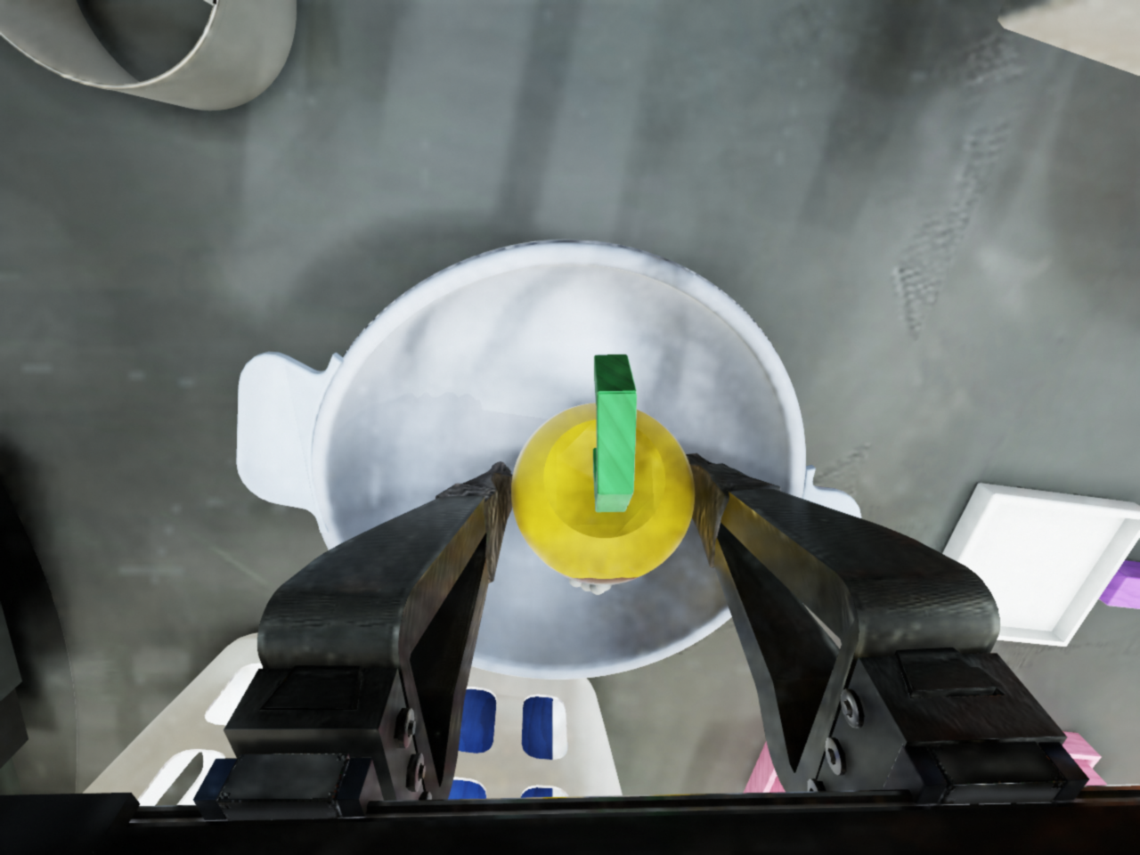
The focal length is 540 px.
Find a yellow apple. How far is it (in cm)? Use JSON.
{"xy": [583, 491], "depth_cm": 12.7}
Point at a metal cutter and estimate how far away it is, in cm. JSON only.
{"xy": [232, 77], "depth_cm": 12.7}
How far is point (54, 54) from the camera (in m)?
0.118
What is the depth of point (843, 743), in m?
0.080
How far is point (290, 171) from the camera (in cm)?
15.1
